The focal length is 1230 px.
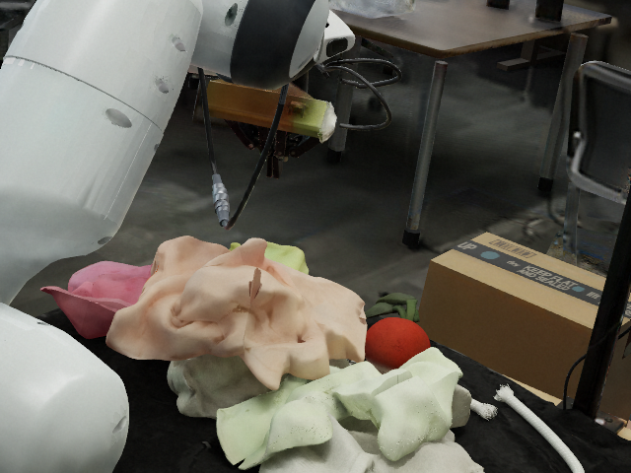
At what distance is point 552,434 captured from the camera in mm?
1389

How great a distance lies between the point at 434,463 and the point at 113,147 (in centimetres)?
62.1

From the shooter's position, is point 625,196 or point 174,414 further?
point 625,196

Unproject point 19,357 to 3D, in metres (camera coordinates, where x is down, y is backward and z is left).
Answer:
(0.068, -0.693, 0.167)

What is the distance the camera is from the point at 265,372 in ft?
4.206

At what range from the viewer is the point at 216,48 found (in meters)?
0.845

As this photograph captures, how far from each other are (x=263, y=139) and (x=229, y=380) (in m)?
0.307

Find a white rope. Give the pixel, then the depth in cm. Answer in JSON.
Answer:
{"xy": [547, 433], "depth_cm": 139.3}

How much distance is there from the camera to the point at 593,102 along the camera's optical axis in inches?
108.54

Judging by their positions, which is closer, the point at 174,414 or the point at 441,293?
the point at 174,414

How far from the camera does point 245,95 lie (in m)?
1.351

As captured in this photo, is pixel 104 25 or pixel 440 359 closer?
pixel 104 25

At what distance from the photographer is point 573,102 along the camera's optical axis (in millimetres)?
2791

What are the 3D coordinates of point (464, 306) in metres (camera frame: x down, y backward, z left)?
(0.116, -2.010, -0.245)

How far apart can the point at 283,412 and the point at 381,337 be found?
0.882 ft

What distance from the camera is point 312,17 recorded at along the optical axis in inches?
33.27

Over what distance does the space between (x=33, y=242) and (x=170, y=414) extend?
2.011ft

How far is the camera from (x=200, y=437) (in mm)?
1299
